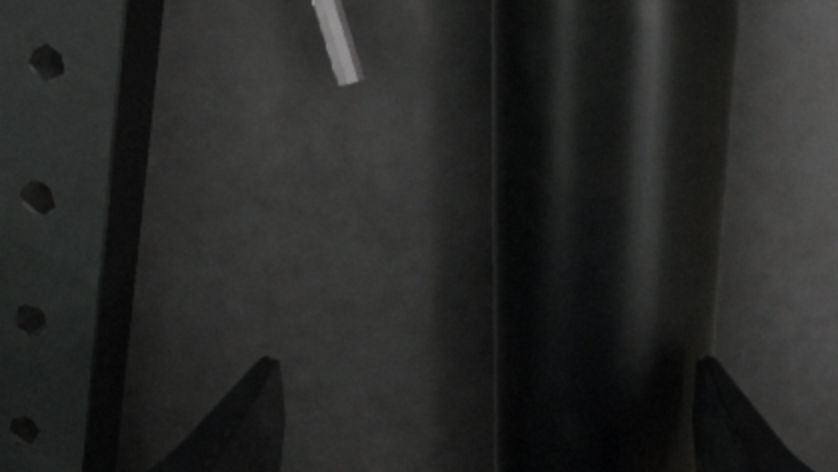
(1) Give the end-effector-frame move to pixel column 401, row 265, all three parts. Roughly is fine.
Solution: left by 2 cm / up by 0 cm / forward by 5 cm
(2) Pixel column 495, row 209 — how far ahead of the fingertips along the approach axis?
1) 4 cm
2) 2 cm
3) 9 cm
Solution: 2)
